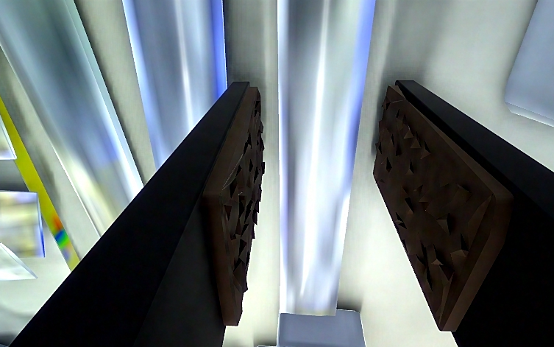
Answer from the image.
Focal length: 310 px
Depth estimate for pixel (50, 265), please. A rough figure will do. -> approx. 11 centimetres
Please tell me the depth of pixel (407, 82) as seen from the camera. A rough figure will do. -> approx. 7 centimetres
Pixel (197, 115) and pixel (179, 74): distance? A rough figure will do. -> approx. 1 centimetre
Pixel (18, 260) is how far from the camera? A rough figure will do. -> approx. 8 centimetres
